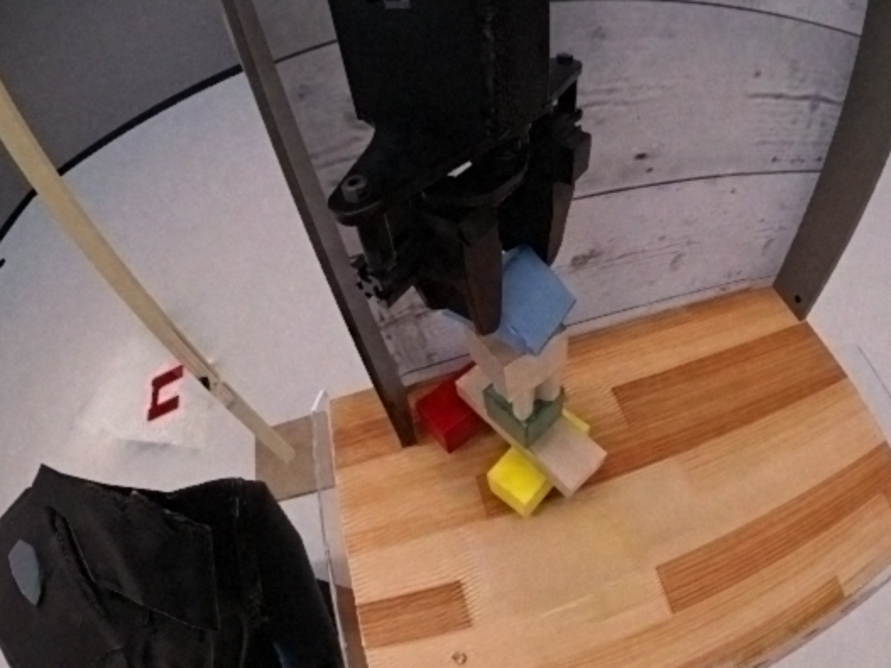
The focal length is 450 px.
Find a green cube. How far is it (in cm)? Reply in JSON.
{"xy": [494, 403], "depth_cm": 21.3}
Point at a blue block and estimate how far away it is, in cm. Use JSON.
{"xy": [530, 291], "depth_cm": 14.5}
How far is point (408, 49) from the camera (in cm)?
7.8
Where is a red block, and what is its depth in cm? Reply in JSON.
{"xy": [455, 432], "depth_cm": 26.3}
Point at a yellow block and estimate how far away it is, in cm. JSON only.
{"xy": [509, 477], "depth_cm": 23.6}
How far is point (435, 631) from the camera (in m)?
0.224
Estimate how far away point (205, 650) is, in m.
0.237
